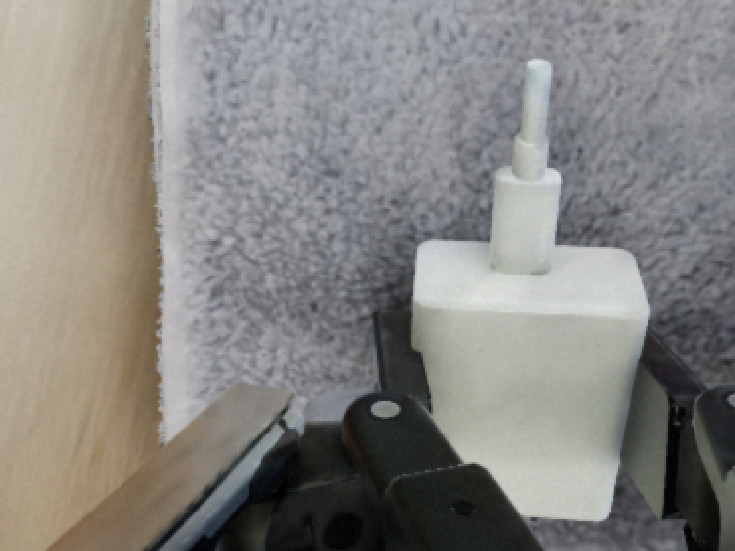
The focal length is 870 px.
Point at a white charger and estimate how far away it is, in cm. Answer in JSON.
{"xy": [562, 407], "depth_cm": 14.7}
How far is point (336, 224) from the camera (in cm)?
16.8
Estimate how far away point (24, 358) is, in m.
0.193
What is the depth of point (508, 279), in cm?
14.5
